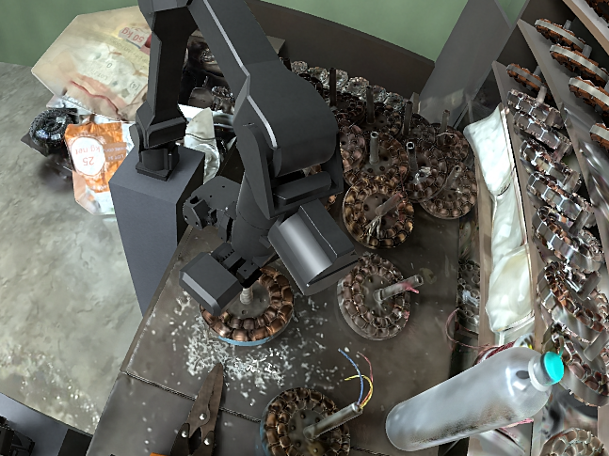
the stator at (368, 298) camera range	61.4cm
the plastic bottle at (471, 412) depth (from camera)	36.8cm
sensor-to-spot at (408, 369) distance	60.6cm
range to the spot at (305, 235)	32.3cm
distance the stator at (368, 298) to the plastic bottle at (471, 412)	27.1cm
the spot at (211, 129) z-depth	141.6cm
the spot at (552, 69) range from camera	64.6cm
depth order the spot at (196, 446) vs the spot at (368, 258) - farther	the spot at (368, 258)
